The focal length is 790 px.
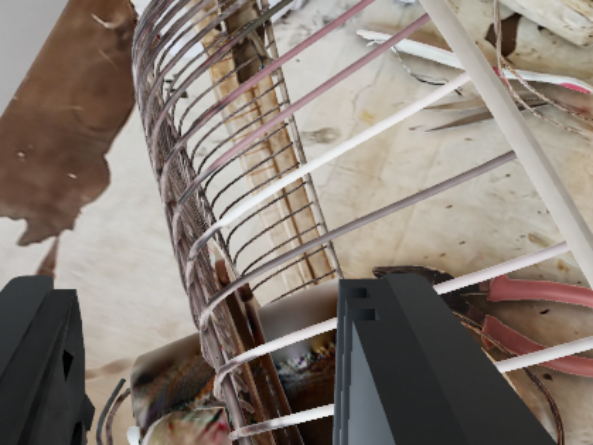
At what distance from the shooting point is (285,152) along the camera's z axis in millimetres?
451

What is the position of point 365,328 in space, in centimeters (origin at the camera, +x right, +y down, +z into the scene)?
(0.5, 0.8, 5.8)

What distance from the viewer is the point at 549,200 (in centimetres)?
11.6

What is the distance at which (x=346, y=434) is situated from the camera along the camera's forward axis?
0.210 feet

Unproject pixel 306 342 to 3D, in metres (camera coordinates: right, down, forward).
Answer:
(0.002, 0.037, 0.248)

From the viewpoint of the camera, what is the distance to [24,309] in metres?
0.059

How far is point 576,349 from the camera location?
4.51 inches

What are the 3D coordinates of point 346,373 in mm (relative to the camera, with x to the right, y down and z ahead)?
(4, 12, 63)

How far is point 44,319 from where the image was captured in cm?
5.9

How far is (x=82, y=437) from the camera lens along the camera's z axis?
62 millimetres

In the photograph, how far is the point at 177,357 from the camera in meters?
0.260

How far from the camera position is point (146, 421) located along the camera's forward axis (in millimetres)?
242
